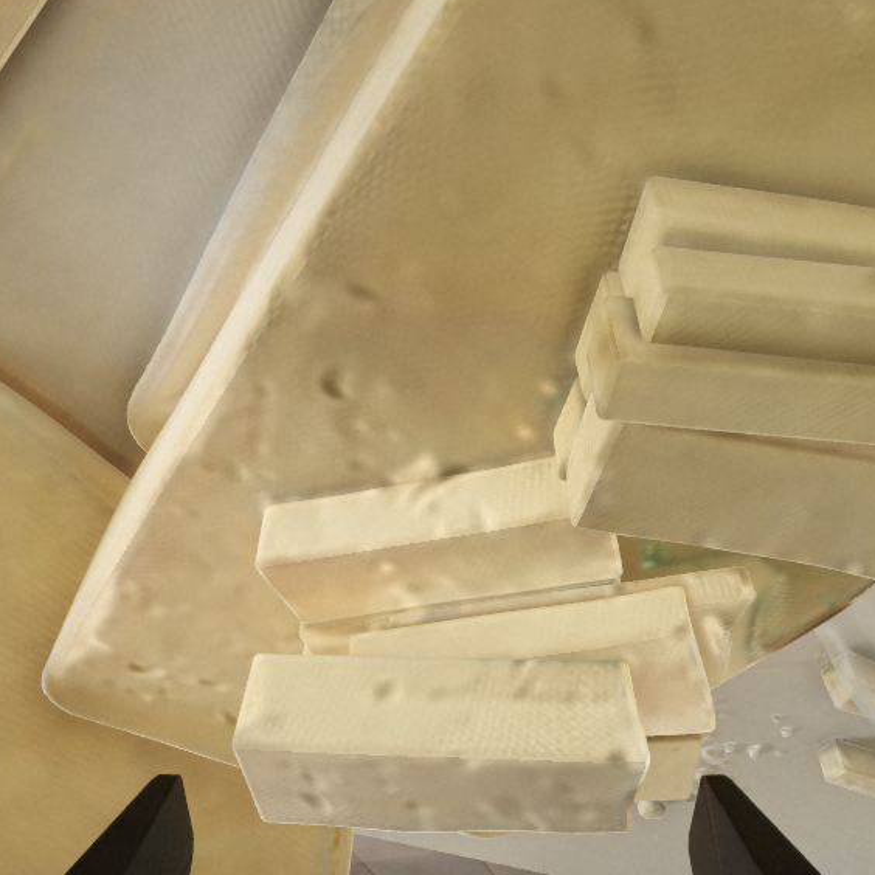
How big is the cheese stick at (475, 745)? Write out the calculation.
True span ~ 5.0 cm
Edge pixels: (232, 741), (648, 748)
Span in pixels = sqrt((648 - 232)**2 + (748 - 741)**2) = 416 px
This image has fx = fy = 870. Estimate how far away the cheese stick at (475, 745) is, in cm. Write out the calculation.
Distance = focal length * true span / span in pixels = 870 * 5.0 / 416 = 10.5 cm
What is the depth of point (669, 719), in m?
0.122
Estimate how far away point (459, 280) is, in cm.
10.4
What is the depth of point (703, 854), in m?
0.108
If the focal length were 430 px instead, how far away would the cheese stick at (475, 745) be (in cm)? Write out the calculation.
Distance = focal length * true span / span in pixels = 430 * 5.0 / 416 = 5.2 cm
